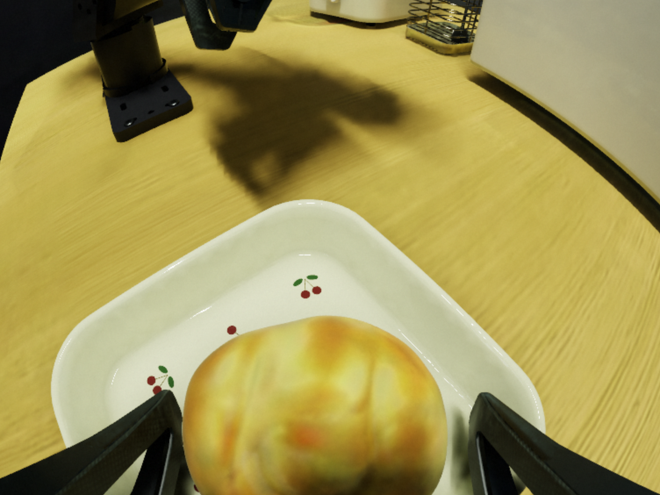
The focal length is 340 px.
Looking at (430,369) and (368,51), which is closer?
(430,369)

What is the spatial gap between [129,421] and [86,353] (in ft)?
0.20

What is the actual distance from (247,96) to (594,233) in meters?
0.28

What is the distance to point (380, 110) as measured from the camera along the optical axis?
24.3cm

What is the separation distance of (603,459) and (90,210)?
0.32 meters

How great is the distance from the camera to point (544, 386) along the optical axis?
4.81 inches

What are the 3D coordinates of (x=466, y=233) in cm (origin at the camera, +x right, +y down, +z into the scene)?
(7.4, -0.7, 17.3)

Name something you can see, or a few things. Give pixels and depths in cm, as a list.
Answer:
- silver wire basket (437,43): 32.3 cm

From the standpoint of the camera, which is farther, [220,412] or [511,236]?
[511,236]

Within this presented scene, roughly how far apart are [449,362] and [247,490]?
0.09 m

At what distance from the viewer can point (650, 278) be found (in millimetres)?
157

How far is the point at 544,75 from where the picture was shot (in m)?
0.22

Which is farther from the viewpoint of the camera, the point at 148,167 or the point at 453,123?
the point at 453,123

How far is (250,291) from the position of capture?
14.7 cm

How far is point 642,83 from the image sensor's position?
0.479 ft

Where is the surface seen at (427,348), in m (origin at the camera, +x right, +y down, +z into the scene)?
(0.040, 0.041, 0.130)

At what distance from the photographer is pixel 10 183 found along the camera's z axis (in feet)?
0.64

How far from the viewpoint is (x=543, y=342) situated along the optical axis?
0.14 m
